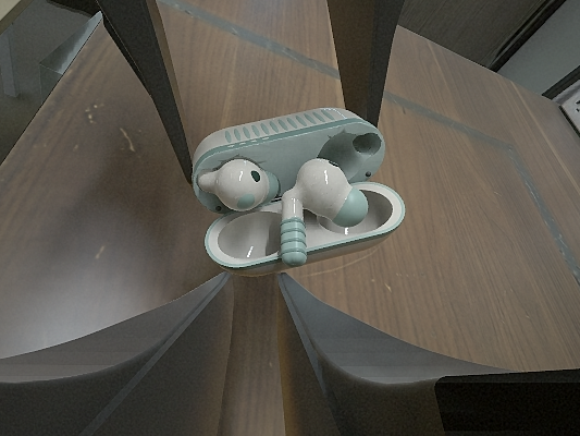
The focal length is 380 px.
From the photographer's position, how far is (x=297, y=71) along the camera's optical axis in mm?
378

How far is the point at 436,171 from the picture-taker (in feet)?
1.24

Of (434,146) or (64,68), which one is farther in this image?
(64,68)

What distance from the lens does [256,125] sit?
0.414 ft

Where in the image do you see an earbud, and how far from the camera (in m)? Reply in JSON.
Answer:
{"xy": [324, 198], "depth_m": 0.107}

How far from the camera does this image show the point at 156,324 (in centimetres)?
5.5

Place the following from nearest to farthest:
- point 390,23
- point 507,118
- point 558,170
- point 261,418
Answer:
point 390,23 < point 261,418 < point 558,170 < point 507,118

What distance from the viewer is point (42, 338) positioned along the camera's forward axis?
0.16 m

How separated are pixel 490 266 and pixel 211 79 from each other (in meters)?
0.28

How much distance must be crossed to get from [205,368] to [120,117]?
0.724 ft

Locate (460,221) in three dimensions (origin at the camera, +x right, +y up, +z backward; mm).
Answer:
(149, -3, -345)

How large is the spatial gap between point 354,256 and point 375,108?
151 mm

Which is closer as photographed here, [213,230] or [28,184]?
[213,230]

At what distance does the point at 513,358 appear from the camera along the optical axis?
0.27 metres

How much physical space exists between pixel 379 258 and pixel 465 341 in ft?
0.25

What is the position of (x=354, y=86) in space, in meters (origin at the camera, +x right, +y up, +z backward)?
(0.022, 0.046, -0.136)

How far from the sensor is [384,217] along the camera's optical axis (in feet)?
0.41

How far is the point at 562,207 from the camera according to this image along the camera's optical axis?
450 millimetres
